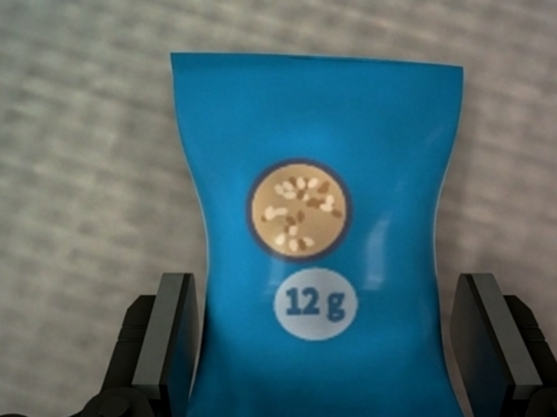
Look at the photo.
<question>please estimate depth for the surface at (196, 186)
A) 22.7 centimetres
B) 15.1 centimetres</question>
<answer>B</answer>
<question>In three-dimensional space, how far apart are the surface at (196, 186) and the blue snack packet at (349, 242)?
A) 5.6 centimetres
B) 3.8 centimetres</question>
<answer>B</answer>
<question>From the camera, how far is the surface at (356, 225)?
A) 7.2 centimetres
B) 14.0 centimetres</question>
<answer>B</answer>
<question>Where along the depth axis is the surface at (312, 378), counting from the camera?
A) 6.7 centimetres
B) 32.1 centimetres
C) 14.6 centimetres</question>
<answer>C</answer>
